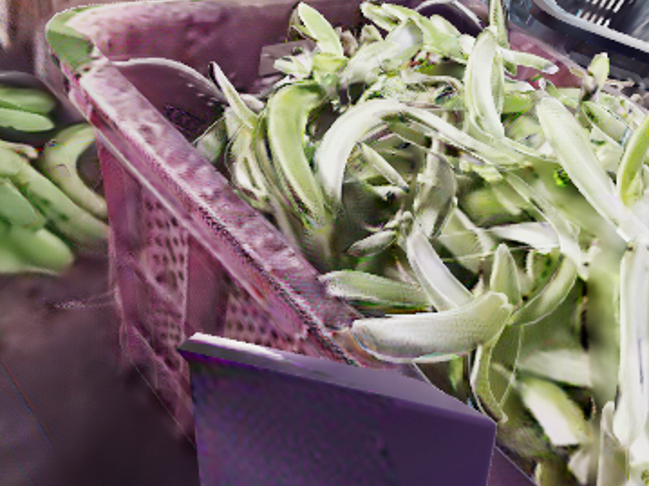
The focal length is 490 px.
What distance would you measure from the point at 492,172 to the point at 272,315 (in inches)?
5.28

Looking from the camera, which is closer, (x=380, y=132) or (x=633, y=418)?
(x=633, y=418)

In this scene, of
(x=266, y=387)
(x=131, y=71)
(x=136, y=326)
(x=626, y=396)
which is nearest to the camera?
(x=266, y=387)

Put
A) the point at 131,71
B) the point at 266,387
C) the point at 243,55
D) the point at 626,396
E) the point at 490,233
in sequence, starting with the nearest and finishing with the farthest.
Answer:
1. the point at 266,387
2. the point at 626,396
3. the point at 490,233
4. the point at 131,71
5. the point at 243,55

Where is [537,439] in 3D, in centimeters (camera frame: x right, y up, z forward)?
(7.4, -6.8, 16.3)

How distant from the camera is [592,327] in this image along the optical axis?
188 mm

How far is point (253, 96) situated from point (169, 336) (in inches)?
7.05

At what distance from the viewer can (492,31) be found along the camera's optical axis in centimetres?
24.9

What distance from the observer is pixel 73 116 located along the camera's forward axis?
22.97 inches

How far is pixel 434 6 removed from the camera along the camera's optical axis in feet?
1.336

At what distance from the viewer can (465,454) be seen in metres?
0.075

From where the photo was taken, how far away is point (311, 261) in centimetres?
21.9

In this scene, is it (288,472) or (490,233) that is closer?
(288,472)

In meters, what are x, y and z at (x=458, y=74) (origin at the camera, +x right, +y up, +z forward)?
(0.100, 0.124, 0.371)

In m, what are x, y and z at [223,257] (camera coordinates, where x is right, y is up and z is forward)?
(-0.041, -0.006, 0.203)

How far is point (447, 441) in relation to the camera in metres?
0.075

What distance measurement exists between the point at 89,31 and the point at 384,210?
165 mm

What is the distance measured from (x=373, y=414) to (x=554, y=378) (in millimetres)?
136

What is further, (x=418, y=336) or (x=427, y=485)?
(x=418, y=336)

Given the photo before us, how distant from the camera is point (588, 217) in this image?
21.5cm

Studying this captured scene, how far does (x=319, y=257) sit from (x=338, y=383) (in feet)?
0.485

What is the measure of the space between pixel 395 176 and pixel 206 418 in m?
0.146

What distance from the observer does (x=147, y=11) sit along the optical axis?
27.3 cm
